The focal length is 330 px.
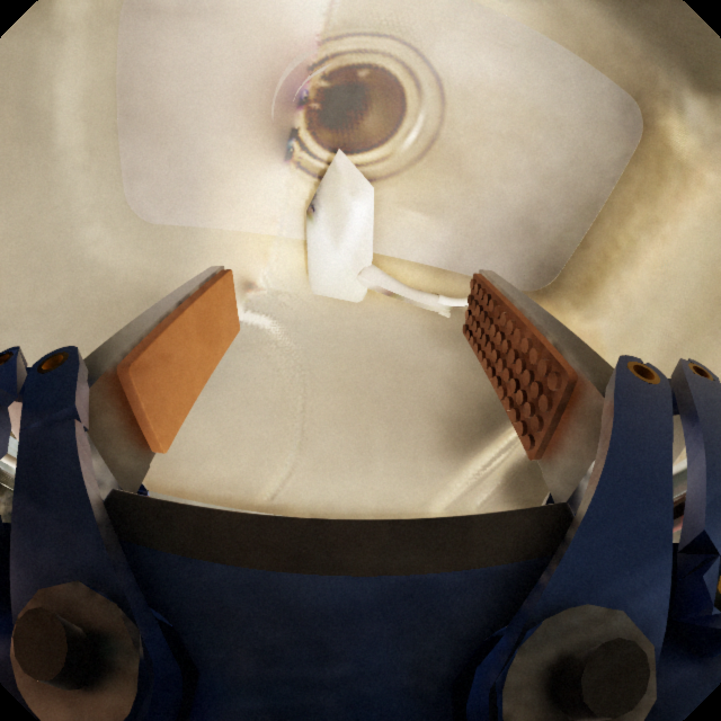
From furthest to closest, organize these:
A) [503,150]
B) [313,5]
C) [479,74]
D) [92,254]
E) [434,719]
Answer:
[92,254] > [503,150] > [479,74] > [313,5] > [434,719]

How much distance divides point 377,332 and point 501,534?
0.708 ft

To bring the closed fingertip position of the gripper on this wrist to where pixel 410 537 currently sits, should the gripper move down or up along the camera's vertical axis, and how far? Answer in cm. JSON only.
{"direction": "down", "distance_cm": 3.7}

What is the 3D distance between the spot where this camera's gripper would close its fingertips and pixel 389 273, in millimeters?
129

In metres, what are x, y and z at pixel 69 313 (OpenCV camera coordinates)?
(-0.199, -0.032, 0.165)

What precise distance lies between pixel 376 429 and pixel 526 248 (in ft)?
0.531

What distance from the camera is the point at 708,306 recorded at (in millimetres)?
129

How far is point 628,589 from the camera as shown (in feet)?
0.043

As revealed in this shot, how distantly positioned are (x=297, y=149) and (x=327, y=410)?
15.6cm

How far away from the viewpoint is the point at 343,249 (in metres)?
0.200

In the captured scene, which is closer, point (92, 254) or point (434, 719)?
point (434, 719)

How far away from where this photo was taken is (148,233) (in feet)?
0.623

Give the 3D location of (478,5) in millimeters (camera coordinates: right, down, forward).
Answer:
(58, -174, 88)

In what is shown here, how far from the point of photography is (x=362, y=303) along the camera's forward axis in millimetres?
235

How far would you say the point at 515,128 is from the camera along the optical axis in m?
0.144

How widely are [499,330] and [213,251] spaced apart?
200mm

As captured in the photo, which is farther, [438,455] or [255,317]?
[255,317]

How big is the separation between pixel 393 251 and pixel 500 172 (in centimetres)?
8.8

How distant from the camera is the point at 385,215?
0.634 feet

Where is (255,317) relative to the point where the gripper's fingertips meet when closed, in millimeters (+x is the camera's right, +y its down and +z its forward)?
(-69, -7, 117)

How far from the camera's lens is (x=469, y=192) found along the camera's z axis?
179 mm

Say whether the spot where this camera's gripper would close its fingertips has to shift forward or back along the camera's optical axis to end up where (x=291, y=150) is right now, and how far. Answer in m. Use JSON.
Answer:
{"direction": "forward", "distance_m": 0.057}

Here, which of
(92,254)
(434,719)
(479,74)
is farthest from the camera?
(92,254)

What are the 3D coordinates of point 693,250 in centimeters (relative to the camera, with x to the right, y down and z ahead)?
(22.5, -7.4, 13.5)

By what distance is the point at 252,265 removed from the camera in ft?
0.704

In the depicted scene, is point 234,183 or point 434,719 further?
point 234,183

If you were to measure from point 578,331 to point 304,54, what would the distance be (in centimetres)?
27.5
